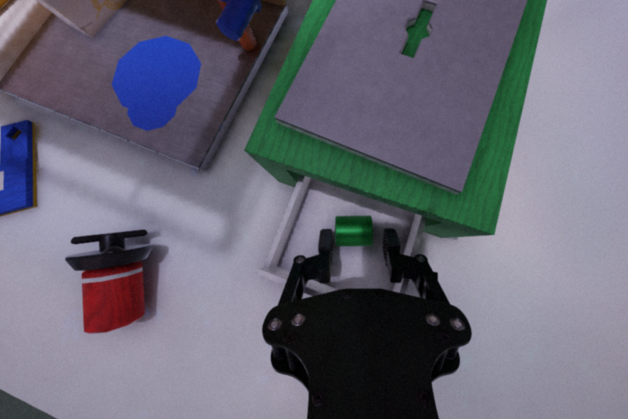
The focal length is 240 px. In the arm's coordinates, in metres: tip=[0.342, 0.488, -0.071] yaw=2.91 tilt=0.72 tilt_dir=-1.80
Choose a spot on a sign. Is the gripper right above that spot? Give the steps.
Sign: pixel (16, 158)
Going straight down, the gripper lands at: (357, 242)
Error right in the picture ≈ -0.300 m
Error up in the picture ≈ 0.075 m
Picture right, in the arm's axes = (cos(yaw), sin(yaw)) = (cos(2.91), sin(2.91)) = (-0.973, 0.230)
Picture up, in the arm's axes = (-sin(yaw), cos(yaw)) = (-0.230, -0.973)
Move = error right · picture right + error up · picture up = -0.300 · (-0.973, 0.230) + 0.075 · (-0.230, -0.973) = (0.275, -0.142) m
Target = tip + move = (0.342, 0.488) + (0.275, -0.142) = (0.617, 0.346) m
Distance to move = √(0.275² + (-0.142)²) = 0.309 m
Lined up (within 0.02 m)? 0.309 ≥ 0.02, so no
